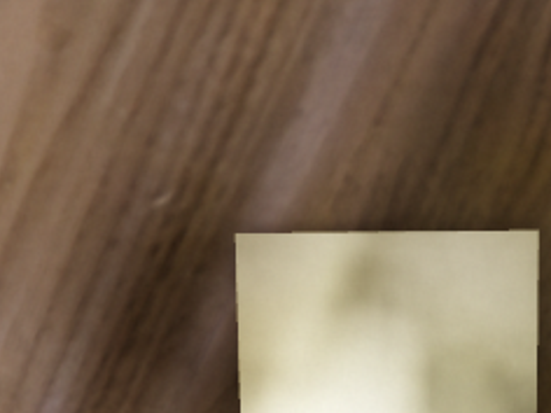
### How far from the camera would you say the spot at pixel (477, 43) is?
The camera is 0.177 metres from the spot at pixel (477, 43).

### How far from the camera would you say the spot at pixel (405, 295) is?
The camera is 0.177 metres from the spot at pixel (405, 295).

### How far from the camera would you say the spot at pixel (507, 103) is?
The camera is 0.175 metres from the spot at pixel (507, 103).

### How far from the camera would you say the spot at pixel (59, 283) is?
The camera is 0.198 metres from the spot at pixel (59, 283).

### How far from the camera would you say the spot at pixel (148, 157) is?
The camera is 0.193 metres from the spot at pixel (148, 157).

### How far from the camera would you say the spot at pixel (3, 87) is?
The camera is 0.201 metres from the spot at pixel (3, 87).

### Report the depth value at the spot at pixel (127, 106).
It's about 0.195 metres away.

